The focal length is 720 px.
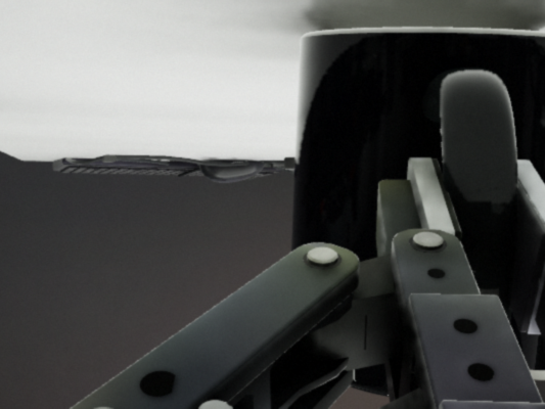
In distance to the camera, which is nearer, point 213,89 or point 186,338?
point 186,338

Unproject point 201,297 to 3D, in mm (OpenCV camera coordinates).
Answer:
(-204, 268, 2067)

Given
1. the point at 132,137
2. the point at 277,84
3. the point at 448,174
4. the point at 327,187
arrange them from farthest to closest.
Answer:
the point at 132,137 → the point at 277,84 → the point at 327,187 → the point at 448,174

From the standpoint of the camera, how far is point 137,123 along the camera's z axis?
1.929 feet

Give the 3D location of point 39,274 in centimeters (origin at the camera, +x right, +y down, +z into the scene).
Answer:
(-63.7, 19.1, 194.8)

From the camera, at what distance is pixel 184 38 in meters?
0.25

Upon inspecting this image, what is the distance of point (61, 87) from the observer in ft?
1.24

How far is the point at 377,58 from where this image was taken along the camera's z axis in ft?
0.59

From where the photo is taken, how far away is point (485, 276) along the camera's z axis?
0.465 feet

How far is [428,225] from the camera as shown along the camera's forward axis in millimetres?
131

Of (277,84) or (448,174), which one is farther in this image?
(277,84)

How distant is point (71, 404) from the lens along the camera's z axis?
6.491 feet

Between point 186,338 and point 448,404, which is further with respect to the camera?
point 186,338

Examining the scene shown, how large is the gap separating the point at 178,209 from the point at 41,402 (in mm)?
649

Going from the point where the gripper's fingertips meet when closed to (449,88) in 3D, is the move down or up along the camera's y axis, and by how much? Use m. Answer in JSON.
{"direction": "up", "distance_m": 0.023}

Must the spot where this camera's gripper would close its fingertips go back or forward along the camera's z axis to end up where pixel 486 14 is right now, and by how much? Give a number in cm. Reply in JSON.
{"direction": "forward", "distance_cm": 4.5}

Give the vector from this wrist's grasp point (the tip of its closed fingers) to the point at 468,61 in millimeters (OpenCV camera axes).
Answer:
(4, -33, 9)

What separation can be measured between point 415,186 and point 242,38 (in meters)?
0.12

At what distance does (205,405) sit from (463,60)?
120 millimetres

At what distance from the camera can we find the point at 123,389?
8.9cm

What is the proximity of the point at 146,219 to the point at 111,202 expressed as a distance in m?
0.11

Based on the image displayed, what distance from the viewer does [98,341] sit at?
6.541 feet

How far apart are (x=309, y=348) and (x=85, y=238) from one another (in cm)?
193.1

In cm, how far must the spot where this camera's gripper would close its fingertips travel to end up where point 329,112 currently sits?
4.5

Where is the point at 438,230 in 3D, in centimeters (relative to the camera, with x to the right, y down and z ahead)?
(2.9, 0.5, 12.6)

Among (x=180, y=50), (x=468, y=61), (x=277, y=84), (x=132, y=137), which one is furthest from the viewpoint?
(x=132, y=137)
